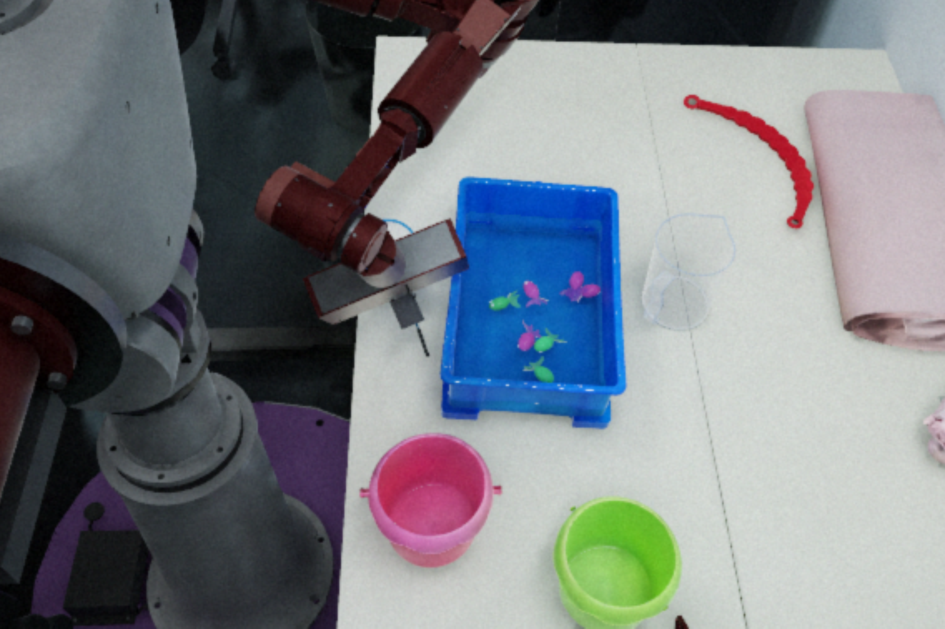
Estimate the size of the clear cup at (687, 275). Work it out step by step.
Actual span ≈ 14.4 cm
Edge pixels: (675, 330), (702, 214)
Apparent span = √((702 - 675)² + (330 - 214)²) = 119 px
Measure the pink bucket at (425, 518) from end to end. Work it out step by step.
Actual span ≈ 11.8 cm
Edge pixels: (389, 538), (477, 451)
Apparent span = √((477 - 389)² + (538 - 451)²) = 124 px
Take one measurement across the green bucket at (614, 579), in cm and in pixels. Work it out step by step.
Actual span ≈ 11.8 cm
Edge pixels: (554, 562), (682, 562)
Apparent span = 682 - 554 = 128 px
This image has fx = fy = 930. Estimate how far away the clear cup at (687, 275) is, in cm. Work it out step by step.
Distance = focal length × actual span / apparent span = 930 × 14.4 / 119 = 112.5 cm
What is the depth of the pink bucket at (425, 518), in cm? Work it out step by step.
Distance = focal length × actual span / apparent span = 930 × 11.8 / 124 = 88.5 cm
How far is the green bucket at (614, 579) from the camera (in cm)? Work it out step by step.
Distance = focal length × actual span / apparent span = 930 × 11.8 / 128 = 85.7 cm
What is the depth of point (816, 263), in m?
1.222
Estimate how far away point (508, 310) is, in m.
1.136
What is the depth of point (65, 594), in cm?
124.1
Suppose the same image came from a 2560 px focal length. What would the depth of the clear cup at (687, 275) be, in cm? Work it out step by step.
Distance = focal length × actual span / apparent span = 2560 × 14.4 / 119 = 309.8 cm
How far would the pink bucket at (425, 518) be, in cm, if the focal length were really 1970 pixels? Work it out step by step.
Distance = focal length × actual span / apparent span = 1970 × 11.8 / 124 = 187.5 cm
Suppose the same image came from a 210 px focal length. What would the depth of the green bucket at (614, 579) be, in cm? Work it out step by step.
Distance = focal length × actual span / apparent span = 210 × 11.8 / 128 = 19.4 cm
